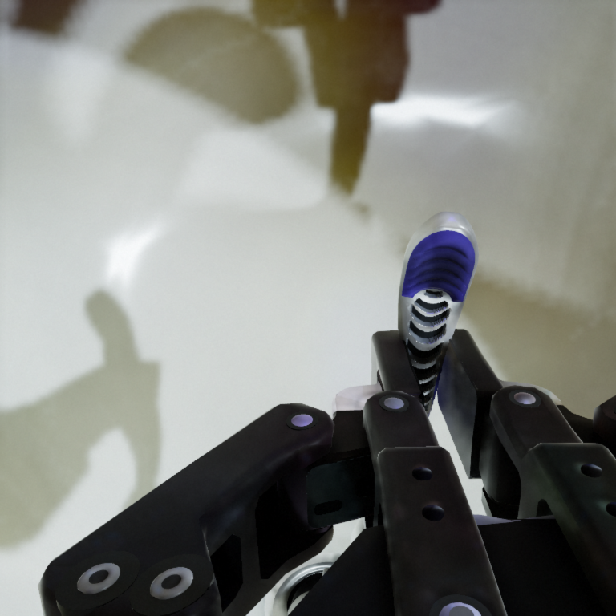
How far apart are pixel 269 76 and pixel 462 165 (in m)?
0.069

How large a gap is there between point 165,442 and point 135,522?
18.3 centimetres

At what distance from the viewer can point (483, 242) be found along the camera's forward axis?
0.227m

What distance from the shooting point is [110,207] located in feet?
0.670

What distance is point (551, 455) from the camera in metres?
0.099

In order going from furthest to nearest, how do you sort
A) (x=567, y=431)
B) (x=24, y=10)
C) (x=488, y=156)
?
(x=488, y=156) → (x=24, y=10) → (x=567, y=431)

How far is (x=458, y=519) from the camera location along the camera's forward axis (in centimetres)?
8.5

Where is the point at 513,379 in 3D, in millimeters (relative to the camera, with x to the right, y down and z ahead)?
(84, 29, 262)

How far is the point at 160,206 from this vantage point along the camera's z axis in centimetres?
20.9

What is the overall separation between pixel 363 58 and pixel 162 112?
0.196 feet

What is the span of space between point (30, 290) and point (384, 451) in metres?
0.156

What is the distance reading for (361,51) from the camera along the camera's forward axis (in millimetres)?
179

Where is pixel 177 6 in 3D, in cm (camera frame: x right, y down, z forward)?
(-3.3, -7.6, 16.0)

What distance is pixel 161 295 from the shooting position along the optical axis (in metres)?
0.232

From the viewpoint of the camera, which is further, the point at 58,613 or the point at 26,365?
the point at 26,365

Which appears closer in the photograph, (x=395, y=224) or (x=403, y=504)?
(x=403, y=504)

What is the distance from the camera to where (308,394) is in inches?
10.43
